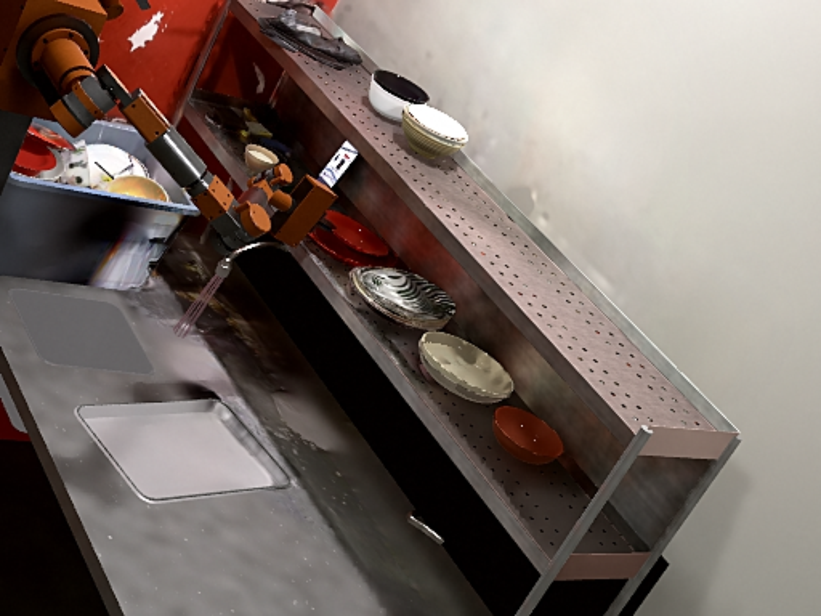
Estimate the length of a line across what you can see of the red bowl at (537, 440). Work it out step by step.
True size ≈ 16.2 cm
Edge pixels: (494, 412), (554, 458)
Size in pixels = √((554 - 494)² + (458 - 412)²) = 76 px
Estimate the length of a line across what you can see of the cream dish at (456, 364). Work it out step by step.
True size ≈ 23.2 cm
Edge pixels: (421, 339), (512, 391)
Size in pixels = √((512 - 421)² + (391 - 339)²) = 105 px
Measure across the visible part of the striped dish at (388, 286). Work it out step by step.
True size ≈ 19.5 cm
Edge pixels: (357, 269), (432, 307)
Size in pixels = √((432 - 357)² + (307 - 269)²) = 84 px
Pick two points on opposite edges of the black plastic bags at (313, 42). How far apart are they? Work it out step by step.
True size ≈ 23.9 cm
Edge pixels: (269, 17), (350, 64)
Size in pixels = √((350 - 269)² + (64 - 17)²) = 94 px
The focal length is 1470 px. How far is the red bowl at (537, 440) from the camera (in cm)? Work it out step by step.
Distance = focal length · true size / size in pixels = 1470 · 16.2 / 76 = 313.3 cm
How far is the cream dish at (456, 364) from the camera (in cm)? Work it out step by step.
Distance = focal length · true size / size in pixels = 1470 · 23.2 / 105 = 324.8 cm
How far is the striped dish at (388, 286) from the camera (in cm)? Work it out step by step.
Distance = focal length · true size / size in pixels = 1470 · 19.5 / 84 = 341.2 cm
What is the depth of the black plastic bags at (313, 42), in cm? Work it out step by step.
Distance = focal length · true size / size in pixels = 1470 · 23.9 / 94 = 373.8 cm
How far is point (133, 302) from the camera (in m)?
3.811
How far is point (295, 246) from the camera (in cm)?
342.9
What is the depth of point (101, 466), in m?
3.146
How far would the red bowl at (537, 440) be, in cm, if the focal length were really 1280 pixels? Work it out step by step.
Distance = focal length · true size / size in pixels = 1280 · 16.2 / 76 = 272.8 cm
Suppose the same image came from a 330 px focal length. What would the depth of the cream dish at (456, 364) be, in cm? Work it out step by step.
Distance = focal length · true size / size in pixels = 330 · 23.2 / 105 = 72.9 cm
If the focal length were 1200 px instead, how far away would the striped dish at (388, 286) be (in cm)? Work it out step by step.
Distance = focal length · true size / size in pixels = 1200 · 19.5 / 84 = 278.6 cm
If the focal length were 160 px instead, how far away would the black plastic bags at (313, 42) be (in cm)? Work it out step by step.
Distance = focal length · true size / size in pixels = 160 · 23.9 / 94 = 40.7 cm
